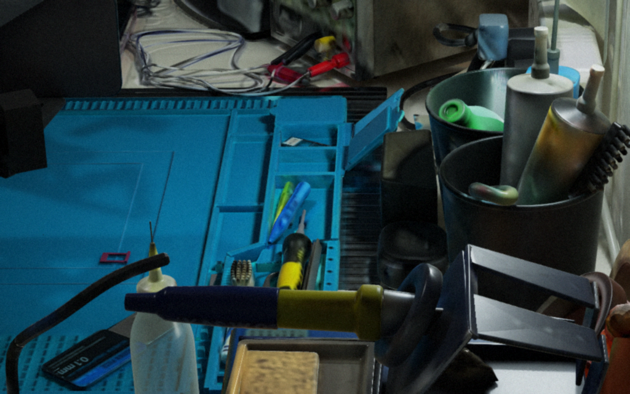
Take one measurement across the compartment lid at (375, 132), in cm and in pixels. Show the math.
Actual span ≈ 5.4 cm
Opposite edges: (345, 160), (401, 110)
Span in pixels = sqrt((401 - 345)^2 + (160 - 110)^2) = 75 px
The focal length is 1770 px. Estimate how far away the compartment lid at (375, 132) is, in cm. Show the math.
Depth = focal length * actual span / span in pixels = 1770 * 5.4 / 75 = 127.4 cm
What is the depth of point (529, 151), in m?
1.06
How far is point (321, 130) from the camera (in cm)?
133.5
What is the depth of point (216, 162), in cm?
130.6
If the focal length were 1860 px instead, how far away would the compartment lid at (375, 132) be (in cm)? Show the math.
Depth = focal length * actual span / span in pixels = 1860 * 5.4 / 75 = 133.9 cm
